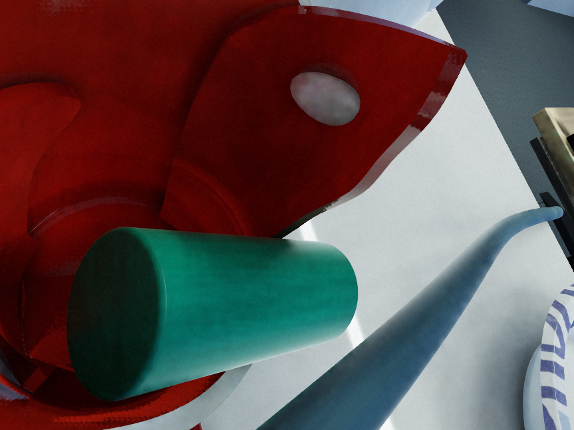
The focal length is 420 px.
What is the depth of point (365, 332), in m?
0.179
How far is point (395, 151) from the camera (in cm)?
8.1
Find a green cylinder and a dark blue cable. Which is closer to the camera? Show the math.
Green cylinder: at (187, 290), depth ~ 6.9 cm
Dark blue cable: at (310, 415), depth ~ 3.8 cm
Compare the depths: 3.8 < 6.9
Closer: dark blue cable
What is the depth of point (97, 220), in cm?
13.8
